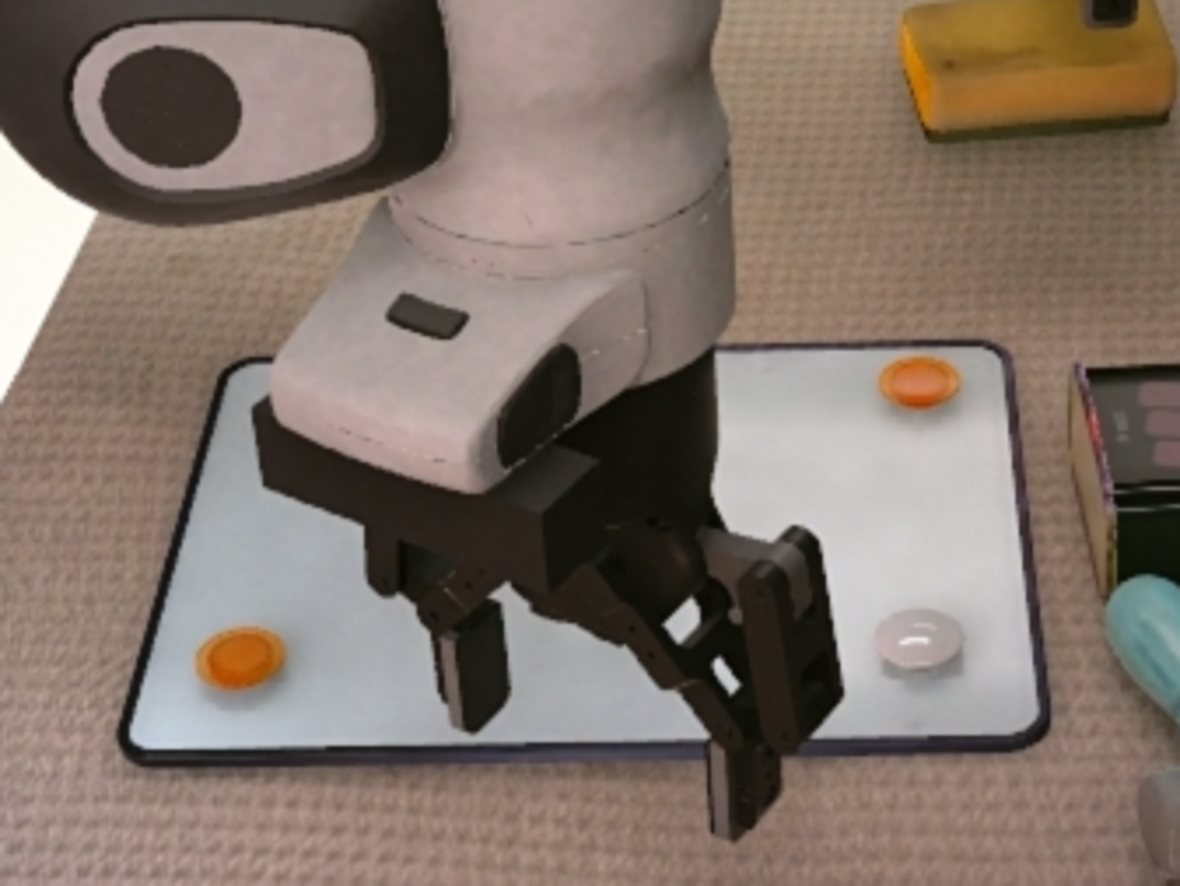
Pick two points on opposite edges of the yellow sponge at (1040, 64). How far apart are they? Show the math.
True size ≈ 11.2 cm
Edge pixels: (907, 74), (1176, 55)
Apparent size = √((1176 − 907)² + (74 − 55)²) = 270 px
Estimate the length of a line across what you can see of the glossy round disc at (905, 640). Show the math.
True size ≈ 2.8 cm
Edge pixels: (875, 640), (962, 640)
Apparent size = 962 − 875 = 87 px
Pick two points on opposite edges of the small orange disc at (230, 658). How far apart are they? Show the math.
True size ≈ 3.0 cm
Edge pixels: (196, 658), (286, 658)
Apparent size = 286 − 196 = 90 px
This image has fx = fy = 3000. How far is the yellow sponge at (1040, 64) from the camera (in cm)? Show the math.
Distance = focal length × true size / apparent size = 3000 × 11.2 / 270 = 124.4 cm
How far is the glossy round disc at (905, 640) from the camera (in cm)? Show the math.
Distance = focal length × true size / apparent size = 3000 × 2.8 / 87 = 96.6 cm
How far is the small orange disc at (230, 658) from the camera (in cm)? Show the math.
Distance = focal length × true size / apparent size = 3000 × 3.0 / 90 = 100.0 cm
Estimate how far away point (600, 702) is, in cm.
97.1
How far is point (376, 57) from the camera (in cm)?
68.4
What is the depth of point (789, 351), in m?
1.131
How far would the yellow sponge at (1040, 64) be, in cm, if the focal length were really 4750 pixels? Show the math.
Distance = focal length × true size / apparent size = 4750 × 11.2 / 270 = 197.0 cm
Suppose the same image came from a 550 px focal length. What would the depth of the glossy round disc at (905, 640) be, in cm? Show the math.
Distance = focal length × true size / apparent size = 550 × 2.8 / 87 = 17.7 cm
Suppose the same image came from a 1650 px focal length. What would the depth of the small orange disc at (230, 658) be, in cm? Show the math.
Distance = focal length × true size / apparent size = 1650 × 3.0 / 90 = 55.0 cm
